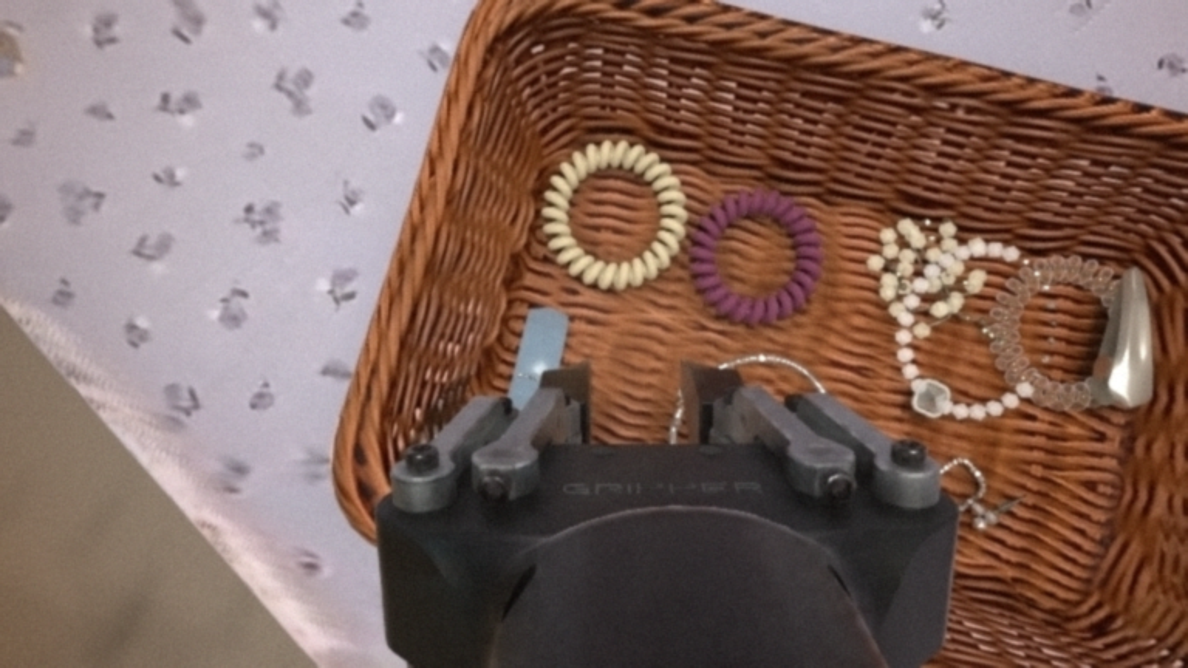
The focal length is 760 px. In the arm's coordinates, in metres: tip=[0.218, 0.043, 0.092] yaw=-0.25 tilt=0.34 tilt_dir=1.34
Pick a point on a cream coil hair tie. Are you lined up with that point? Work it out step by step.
Cream coil hair tie: at (664, 262)
Where the gripper would land: (630, 373)
Error right in the image ≈ 0.012 m
Error up in the image ≈ 0.041 m
Image right, in the arm's axes = (cos(yaw), sin(yaw)) = (cos(-0.25), sin(-0.25)) = (0.969, -0.247)
Image up, in the arm's axes = (-sin(yaw), cos(yaw)) = (0.247, 0.969)
Move = error right × image right + error up × image up = 0.012 × (0.969, -0.247) + 0.041 × (0.247, 0.969) = (0.022, 0.037) m
Goal = tip + move = (0.218, 0.043) + (0.022, 0.037) = (0.240, 0.080) m
Length of the move = √(0.022² + 0.037²) = 0.043 m
Lined up (within 0.02 m)? 0.043 ≥ 0.02, so no
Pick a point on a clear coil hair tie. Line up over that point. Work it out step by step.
Clear coil hair tie: at (1007, 331)
Where the gripper would land: (630, 373)
Error right in the image ≈ 0.135 m
Error up in the image ≈ 0.015 m
Image right, in the arm's axes = (cos(yaw), sin(yaw)) = (cos(-0.25), sin(-0.25)) = (0.969, -0.247)
Image up, in the arm's axes = (-sin(yaw), cos(yaw)) = (0.247, 0.969)
Move = error right × image right + error up × image up = 0.135 × (0.969, -0.247) + 0.015 × (0.247, 0.969) = (0.135, -0.019) m
Goal = tip + move = (0.218, 0.043) + (0.135, -0.019) = (0.353, 0.024) m
Length of the move = √(0.135² + (-0.019)²) = 0.136 m
Lined up before the move (within 0.02 m)? 0.136 ≥ 0.02, so no
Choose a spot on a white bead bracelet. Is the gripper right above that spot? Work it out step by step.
White bead bracelet: at (924, 395)
Where the gripper would land: (630, 373)
Error right in the image ≈ 0.102 m
Error up in the image ≈ -0.008 m
Image right, in the arm's axes = (cos(yaw), sin(yaw)) = (cos(-0.25), sin(-0.25)) = (0.969, -0.247)
Image up, in the arm's axes = (-sin(yaw), cos(yaw)) = (0.247, 0.969)
Move = error right × image right + error up × image up = 0.102 × (0.969, -0.247) + (-0.008) × (0.247, 0.969) = (0.097, -0.033) m
Goal = tip + move = (0.218, 0.043) + (0.097, -0.033) = (0.315, 0.010) m
Length of the move = √(0.097² + (-0.033)²) = 0.102 m
Lined up (within 0.02 m)? 0.102 ≥ 0.02, so no
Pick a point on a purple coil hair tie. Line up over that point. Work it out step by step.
Purple coil hair tie: at (726, 300)
Where the gripper would land: (630, 373)
Error right in the image ≈ 0.035 m
Error up in the image ≈ 0.026 m
Image right, in the arm's axes = (cos(yaw), sin(yaw)) = (cos(-0.25), sin(-0.25)) = (0.969, -0.247)
Image up, in the arm's axes = (-sin(yaw), cos(yaw)) = (0.247, 0.969)
Move = error right × image right + error up × image up = 0.035 × (0.969, -0.247) + 0.026 × (0.247, 0.969) = (0.040, 0.017) m
Goal = tip + move = (0.218, 0.043) + (0.040, 0.017) = (0.258, 0.060) m
Length of the move = √(0.040² + 0.017²) = 0.043 m
Lined up before the move (within 0.02 m)? 0.043 ≥ 0.02, so no
